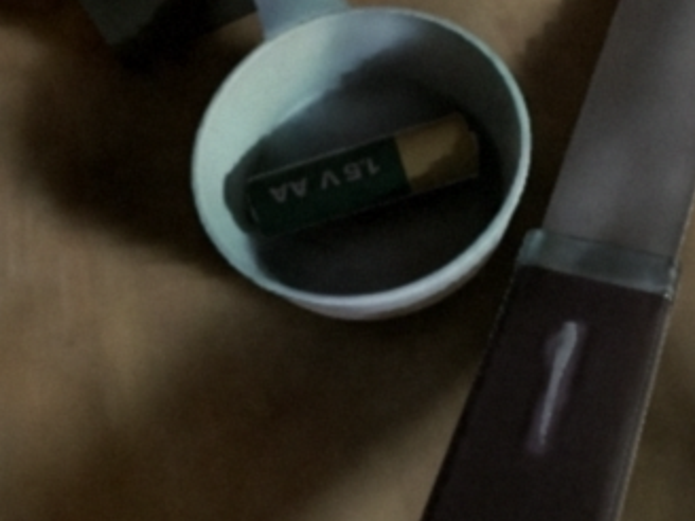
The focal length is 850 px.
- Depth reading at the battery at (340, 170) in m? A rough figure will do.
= 0.18
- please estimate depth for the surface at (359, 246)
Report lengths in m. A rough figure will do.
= 0.19
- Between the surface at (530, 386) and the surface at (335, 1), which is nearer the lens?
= surface at (530, 386)
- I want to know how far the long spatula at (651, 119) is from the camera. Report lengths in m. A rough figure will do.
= 0.18
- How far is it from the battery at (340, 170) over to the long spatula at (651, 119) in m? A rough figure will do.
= 0.07
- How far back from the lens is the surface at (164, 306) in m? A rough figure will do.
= 0.20
